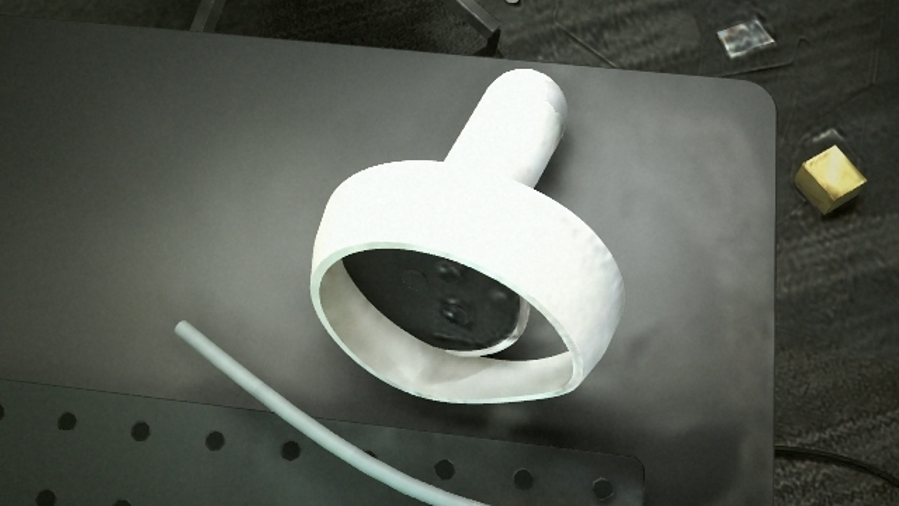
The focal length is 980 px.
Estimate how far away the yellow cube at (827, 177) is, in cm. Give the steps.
Actual span ≈ 6.8 cm
Opposite edges: (811, 159), (848, 200)
Span in pixels = √((848 − 811)² + (200 − 159)²) = 55 px
Distance = focal length × actual span / span in pixels = 980 × 6.8 / 55 = 121.2 cm
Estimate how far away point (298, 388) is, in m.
0.343
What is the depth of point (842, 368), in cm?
110.0
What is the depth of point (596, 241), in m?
0.272
